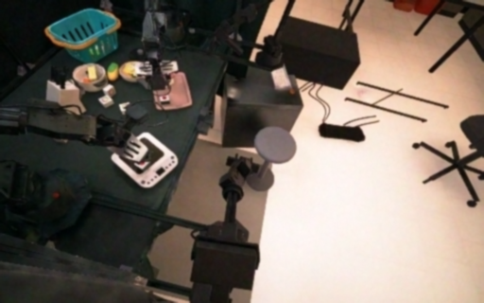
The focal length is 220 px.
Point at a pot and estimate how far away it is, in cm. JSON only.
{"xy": [81, 72], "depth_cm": 94.1}
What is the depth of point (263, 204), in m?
1.581
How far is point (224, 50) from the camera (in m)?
1.215
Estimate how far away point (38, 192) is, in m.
0.590
